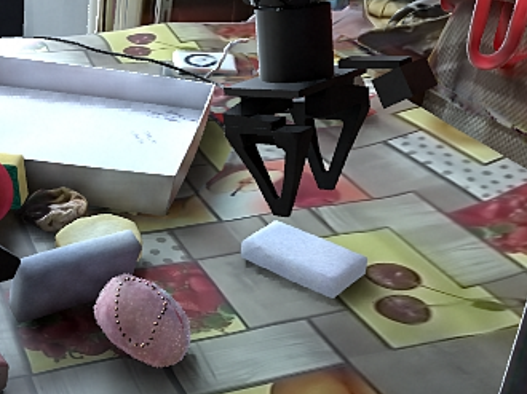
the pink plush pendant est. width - 0.048 metres.
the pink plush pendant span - 0.067 metres.
